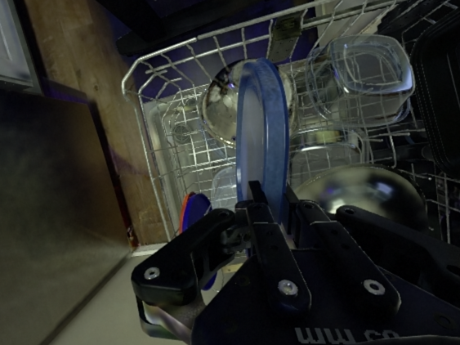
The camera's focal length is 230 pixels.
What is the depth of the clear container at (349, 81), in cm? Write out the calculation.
Physical span ~ 16.1 cm
Edge pixels: (355, 34), (365, 127)
Span in the image = sqrt((365 - 355)**2 + (127 - 34)**2) = 94 px
Depth = focal length * physical span / span in the image = 230 * 16.1 / 94 = 39.4 cm
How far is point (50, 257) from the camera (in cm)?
71.6
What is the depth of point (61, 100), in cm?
89.0
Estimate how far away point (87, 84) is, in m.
1.094
